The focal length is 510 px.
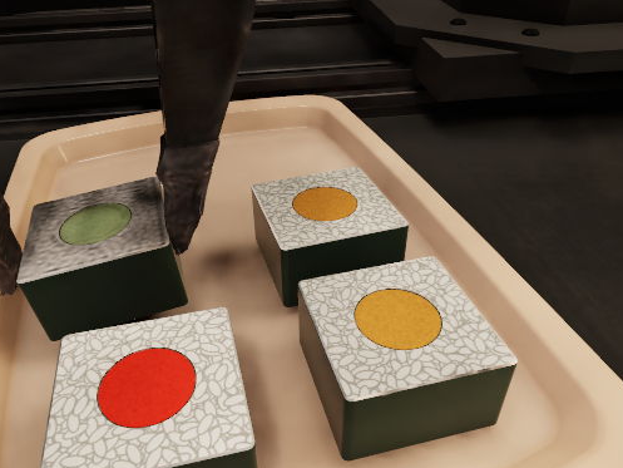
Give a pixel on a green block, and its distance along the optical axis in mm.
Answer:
(83, 270), 117 mm

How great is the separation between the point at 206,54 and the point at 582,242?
0.14m

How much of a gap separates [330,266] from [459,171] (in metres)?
0.11

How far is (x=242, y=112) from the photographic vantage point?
0.808 feet

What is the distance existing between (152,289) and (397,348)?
2.43 inches

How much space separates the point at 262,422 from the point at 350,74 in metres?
0.20

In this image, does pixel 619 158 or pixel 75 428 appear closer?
pixel 75 428

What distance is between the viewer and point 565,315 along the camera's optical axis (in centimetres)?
15.3

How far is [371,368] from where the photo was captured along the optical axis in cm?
10.2

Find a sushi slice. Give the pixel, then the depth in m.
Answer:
(404,366), 0.103 m

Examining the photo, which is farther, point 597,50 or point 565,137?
point 565,137

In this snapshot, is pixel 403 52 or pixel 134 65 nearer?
pixel 403 52

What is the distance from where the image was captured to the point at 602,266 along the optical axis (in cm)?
17.2

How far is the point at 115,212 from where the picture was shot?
0.13 m

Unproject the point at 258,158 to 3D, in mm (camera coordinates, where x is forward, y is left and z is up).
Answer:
(224, 23, 33)

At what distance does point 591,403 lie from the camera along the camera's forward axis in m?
0.12

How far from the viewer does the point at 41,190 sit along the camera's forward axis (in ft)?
0.64

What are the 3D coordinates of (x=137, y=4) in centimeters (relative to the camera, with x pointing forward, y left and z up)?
(44.5, 15.3, 20.1)

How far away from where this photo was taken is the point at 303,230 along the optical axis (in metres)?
0.14
